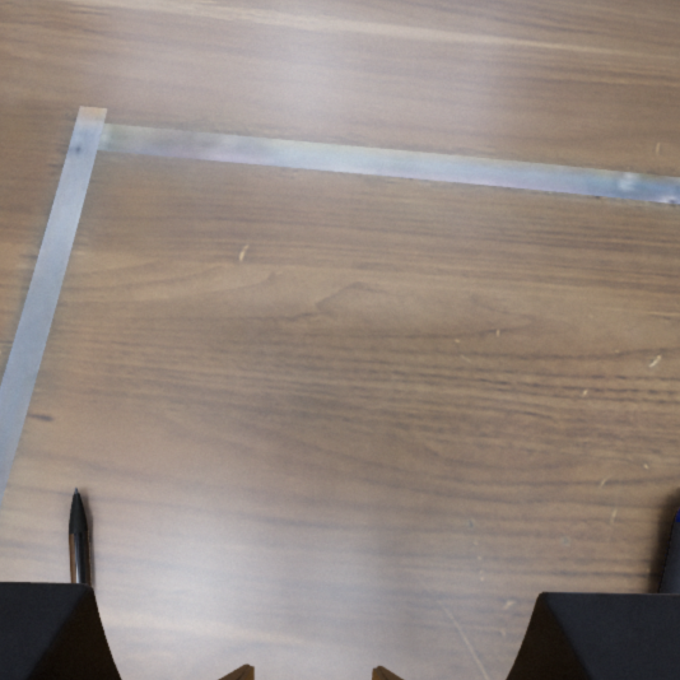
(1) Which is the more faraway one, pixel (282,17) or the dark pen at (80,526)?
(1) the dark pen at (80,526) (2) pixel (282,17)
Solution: 2
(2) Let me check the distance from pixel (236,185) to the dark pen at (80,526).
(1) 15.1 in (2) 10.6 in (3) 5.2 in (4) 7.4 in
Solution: 4
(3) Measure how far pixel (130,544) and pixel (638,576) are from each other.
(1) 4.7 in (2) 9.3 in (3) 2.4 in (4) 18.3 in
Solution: 2
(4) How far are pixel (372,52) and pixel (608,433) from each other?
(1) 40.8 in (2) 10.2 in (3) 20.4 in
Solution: 2
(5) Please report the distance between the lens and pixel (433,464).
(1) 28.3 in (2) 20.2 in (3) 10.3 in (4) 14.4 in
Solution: 3
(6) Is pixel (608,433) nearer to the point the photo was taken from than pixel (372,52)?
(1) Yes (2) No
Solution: 1
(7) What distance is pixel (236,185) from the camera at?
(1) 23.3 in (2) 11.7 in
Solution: 2
